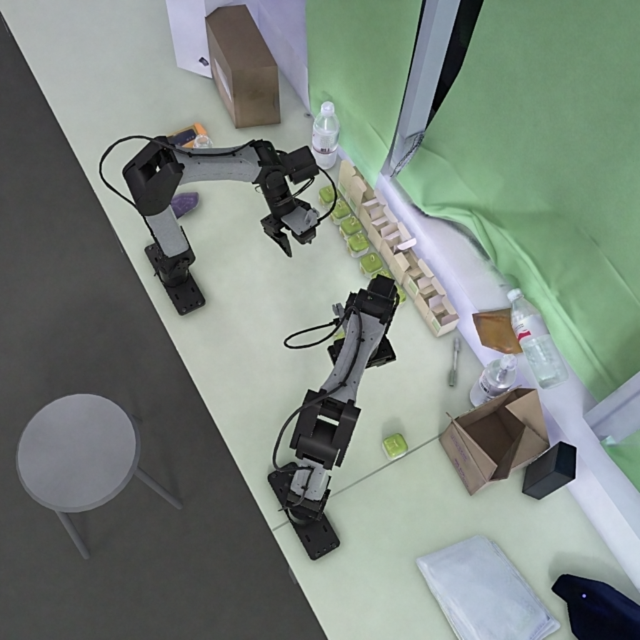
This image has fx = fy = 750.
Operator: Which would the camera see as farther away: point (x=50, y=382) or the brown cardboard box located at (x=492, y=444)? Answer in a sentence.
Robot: Given point (x=50, y=382) and the brown cardboard box located at (x=492, y=444), the farther one from the lens is point (x=50, y=382).
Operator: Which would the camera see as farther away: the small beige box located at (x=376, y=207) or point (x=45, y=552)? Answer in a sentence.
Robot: Given the small beige box located at (x=376, y=207) and point (x=45, y=552), the farther one from the lens is point (x=45, y=552).
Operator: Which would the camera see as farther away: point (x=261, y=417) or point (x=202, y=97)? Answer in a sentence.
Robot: Given point (x=261, y=417) and point (x=202, y=97), the farther one from the lens is point (x=202, y=97).
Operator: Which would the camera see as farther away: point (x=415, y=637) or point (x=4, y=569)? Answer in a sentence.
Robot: Given point (x=415, y=637) and point (x=4, y=569), the farther one from the lens is point (x=4, y=569).
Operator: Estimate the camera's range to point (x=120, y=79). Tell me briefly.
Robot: The picture puts point (x=120, y=79) at a depth of 202 centimetres.
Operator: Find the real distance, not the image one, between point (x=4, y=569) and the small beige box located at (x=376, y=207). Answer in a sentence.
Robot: The Euclidean distance from point (x=4, y=569) to the small beige box located at (x=376, y=207) measures 150 centimetres.
